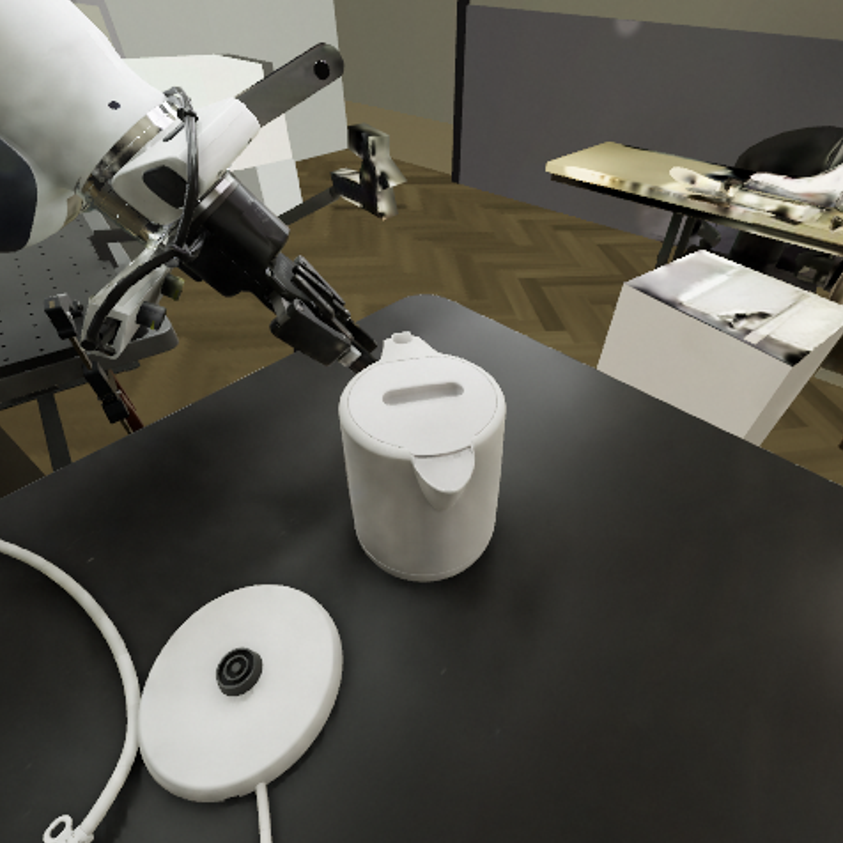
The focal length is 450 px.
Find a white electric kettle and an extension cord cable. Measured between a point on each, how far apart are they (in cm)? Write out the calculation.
White electric kettle: at (388, 415), depth ≈ 31.0 cm
Extension cord cable: at (133, 707), depth ≈ 30.7 cm
Offset across the image ≈ 26.6 cm
Depth offset = 31.0 - 30.7 = 0.3 cm
Distance = √(offset across the image² + depth offset²) = √(26.6² + 0.3²) = 26.6 cm
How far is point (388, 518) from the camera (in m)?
0.333
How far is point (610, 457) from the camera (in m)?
0.512
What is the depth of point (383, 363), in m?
0.358
